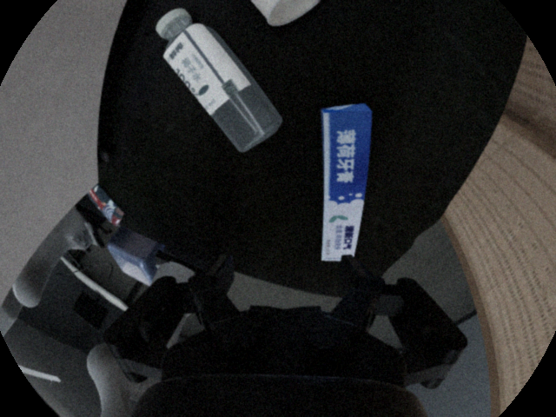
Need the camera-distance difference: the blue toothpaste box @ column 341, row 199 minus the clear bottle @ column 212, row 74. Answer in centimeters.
8.2 cm
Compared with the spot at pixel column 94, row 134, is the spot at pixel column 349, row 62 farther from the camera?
no
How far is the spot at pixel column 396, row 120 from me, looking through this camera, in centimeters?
20.0 cm
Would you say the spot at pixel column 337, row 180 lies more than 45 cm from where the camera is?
no
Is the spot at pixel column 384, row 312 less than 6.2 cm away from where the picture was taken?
no
